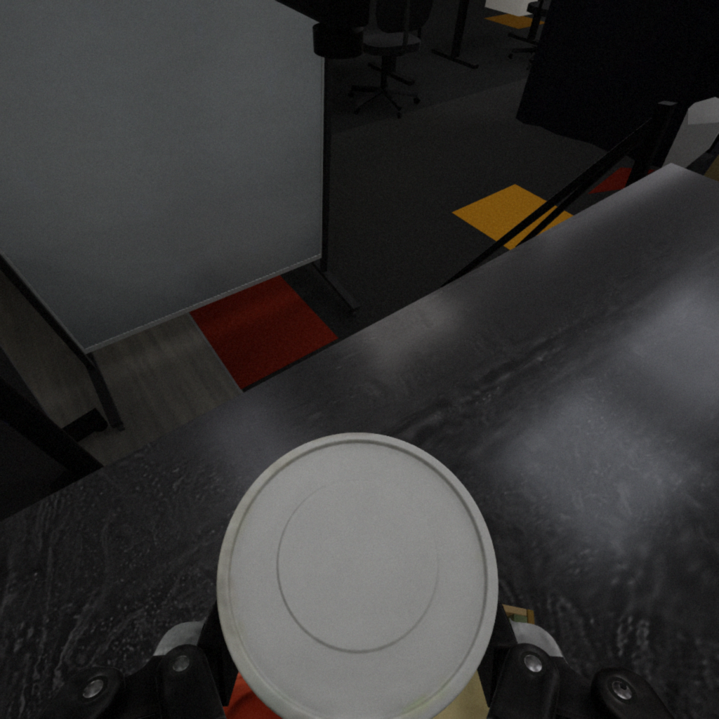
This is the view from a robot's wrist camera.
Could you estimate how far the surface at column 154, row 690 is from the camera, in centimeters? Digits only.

10.0

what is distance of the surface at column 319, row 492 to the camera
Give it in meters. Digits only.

0.127

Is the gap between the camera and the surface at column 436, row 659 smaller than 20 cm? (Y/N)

Y

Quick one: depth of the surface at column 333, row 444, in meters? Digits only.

0.138

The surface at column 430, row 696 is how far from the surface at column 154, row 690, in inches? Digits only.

2.7

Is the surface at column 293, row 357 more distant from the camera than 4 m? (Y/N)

N

